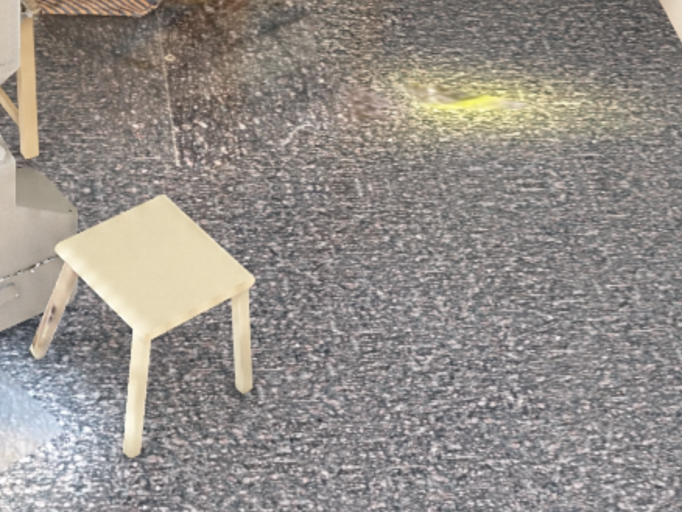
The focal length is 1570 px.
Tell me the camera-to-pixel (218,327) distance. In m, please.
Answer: 4.32m.
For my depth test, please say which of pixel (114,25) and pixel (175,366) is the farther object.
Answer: Pixel (114,25).
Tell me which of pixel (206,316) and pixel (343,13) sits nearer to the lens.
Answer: Pixel (206,316).
